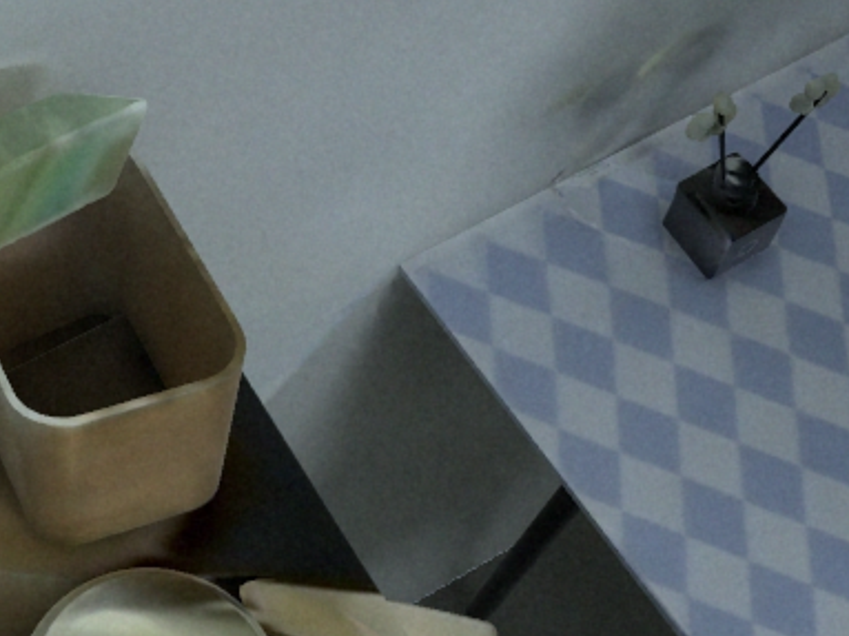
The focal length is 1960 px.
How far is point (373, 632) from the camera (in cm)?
79.6
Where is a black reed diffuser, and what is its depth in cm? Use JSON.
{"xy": [719, 218], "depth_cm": 106.1}
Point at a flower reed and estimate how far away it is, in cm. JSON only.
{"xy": [725, 109], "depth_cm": 98.6}
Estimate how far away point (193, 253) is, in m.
0.730
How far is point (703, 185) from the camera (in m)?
1.071
